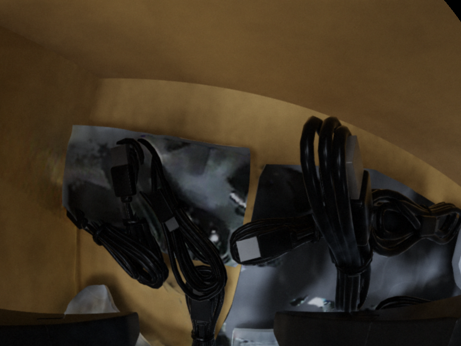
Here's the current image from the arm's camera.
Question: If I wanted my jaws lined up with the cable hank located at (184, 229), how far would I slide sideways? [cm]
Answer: Left: 1.2 cm

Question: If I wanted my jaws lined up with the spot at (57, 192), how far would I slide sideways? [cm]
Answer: Left: 10.0 cm

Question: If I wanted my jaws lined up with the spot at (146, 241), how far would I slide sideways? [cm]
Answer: Left: 3.7 cm

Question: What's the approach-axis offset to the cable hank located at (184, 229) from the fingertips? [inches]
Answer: Roughly 1.5 in

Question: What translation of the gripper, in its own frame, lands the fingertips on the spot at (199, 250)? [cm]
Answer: Left: 0.3 cm, up: 2.5 cm and forward: 3.6 cm

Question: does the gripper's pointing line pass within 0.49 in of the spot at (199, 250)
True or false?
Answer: False

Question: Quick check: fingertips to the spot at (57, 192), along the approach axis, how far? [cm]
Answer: Roughly 4.2 cm

